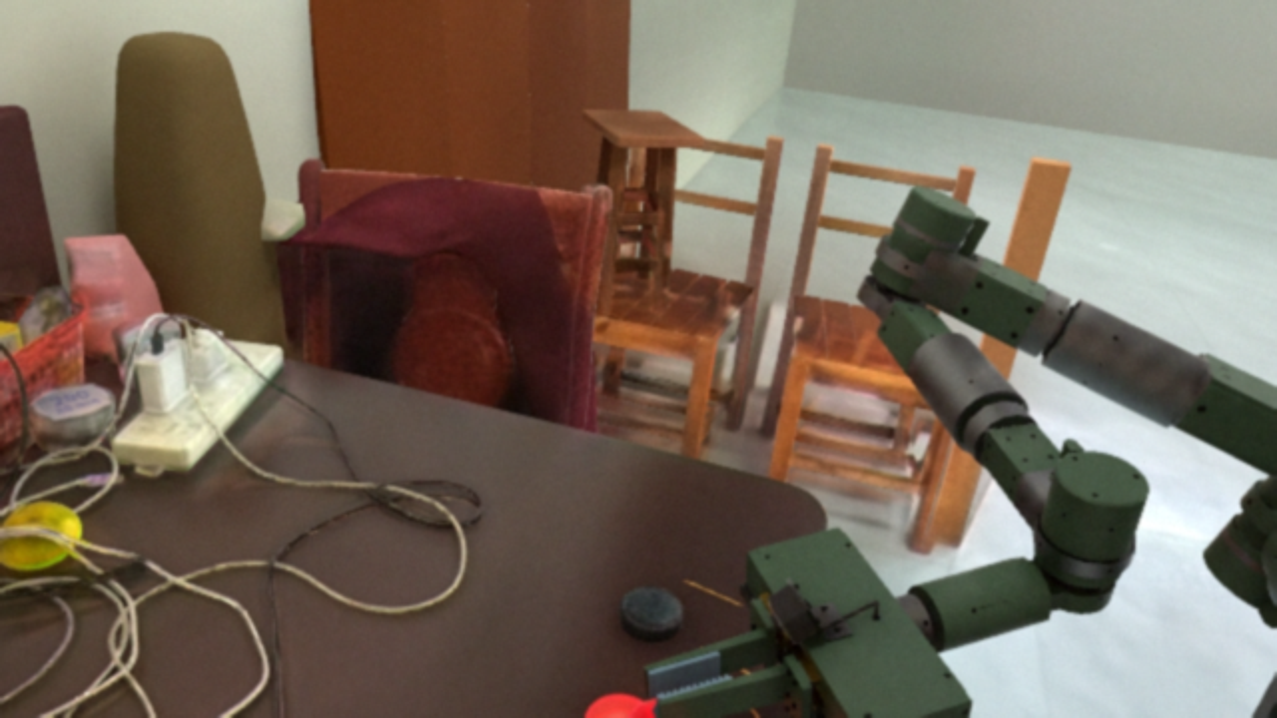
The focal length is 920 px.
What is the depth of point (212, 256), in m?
1.110
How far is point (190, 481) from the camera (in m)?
0.857
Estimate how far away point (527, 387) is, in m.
1.293
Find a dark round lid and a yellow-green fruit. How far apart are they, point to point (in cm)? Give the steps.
Dark round lid: at (635, 607), depth ≈ 74.2 cm
Yellow-green fruit: at (46, 551), depth ≈ 71.4 cm
Difference in the image plane ≈ 45.8 cm
Depth difference = 74.2 - 71.4 = 2.8 cm
Total distance = √(difference in the image plane² + depth difference²) = √(45.8² + 2.8²) = 45.9 cm
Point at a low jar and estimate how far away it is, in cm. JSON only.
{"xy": [72, 417], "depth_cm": 86.4}
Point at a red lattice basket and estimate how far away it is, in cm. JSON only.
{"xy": [36, 361], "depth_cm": 86.7}
